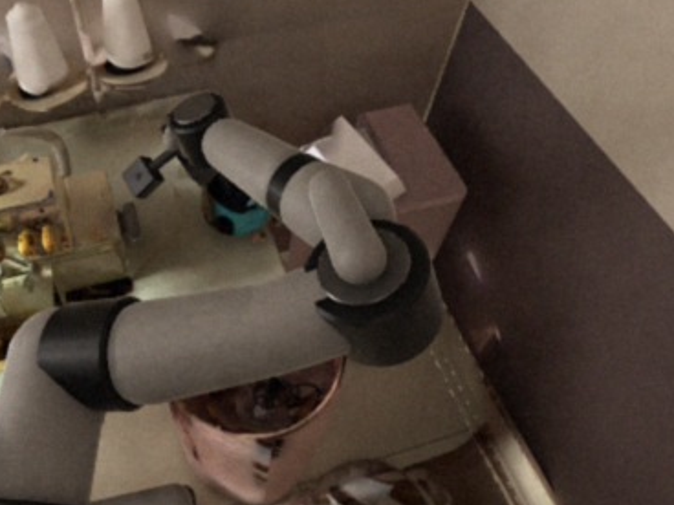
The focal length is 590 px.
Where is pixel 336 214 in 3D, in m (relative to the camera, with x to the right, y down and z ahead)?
(-0.004, -0.027, 0.409)

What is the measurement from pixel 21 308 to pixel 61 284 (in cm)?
6.5

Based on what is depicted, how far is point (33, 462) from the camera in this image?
1.301ft

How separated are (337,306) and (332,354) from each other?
40 mm

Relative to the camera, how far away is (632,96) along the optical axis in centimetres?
97.1

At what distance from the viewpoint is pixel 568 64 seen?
3.506 ft

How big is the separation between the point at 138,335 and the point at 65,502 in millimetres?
121

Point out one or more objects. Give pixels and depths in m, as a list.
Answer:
- thread stand (136, 75): 0.949 m
- large white thread cone (41, 55): 0.833 m

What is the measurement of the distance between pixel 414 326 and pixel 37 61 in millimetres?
755

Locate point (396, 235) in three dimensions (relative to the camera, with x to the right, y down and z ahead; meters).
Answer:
(0.037, -0.013, 0.417)

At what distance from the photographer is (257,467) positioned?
1.113 metres

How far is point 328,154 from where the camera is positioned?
1.115m

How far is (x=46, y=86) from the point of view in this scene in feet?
2.862

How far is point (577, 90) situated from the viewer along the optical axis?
1.067 metres

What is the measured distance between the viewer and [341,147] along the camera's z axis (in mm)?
1129
